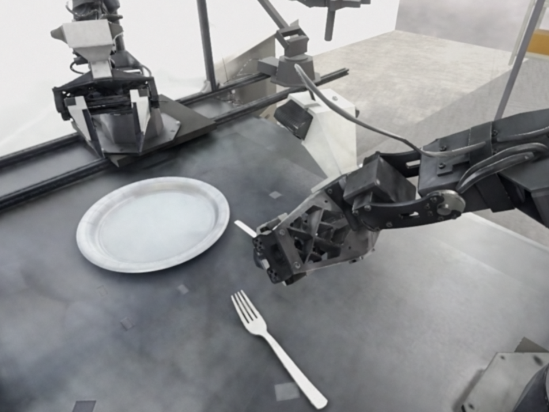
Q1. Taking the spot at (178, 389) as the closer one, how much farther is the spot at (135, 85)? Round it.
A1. About 16 cm further away.

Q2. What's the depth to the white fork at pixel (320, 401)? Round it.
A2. Around 43 cm.

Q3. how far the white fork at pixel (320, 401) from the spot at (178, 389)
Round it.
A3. Around 17 cm.

